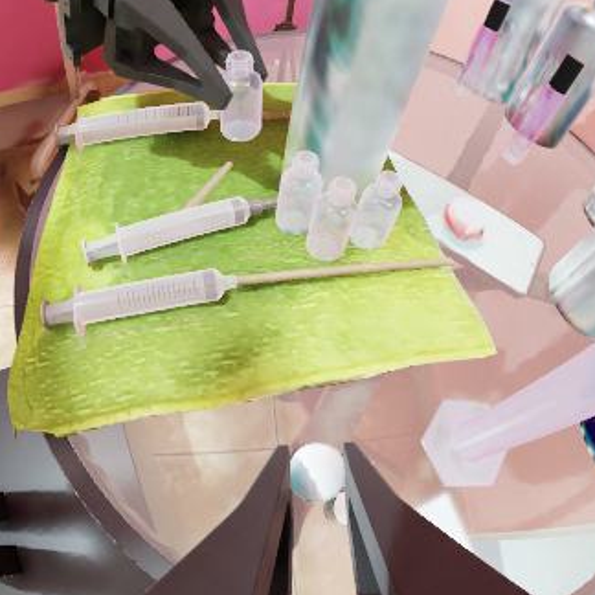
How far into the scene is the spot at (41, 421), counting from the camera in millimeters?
165 millimetres.
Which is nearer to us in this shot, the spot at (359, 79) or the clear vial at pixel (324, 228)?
Closer: the spot at (359, 79)
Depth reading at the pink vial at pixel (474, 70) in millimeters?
Its depth is about 357 millimetres.
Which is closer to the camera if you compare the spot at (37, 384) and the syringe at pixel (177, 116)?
Looks like the spot at (37, 384).
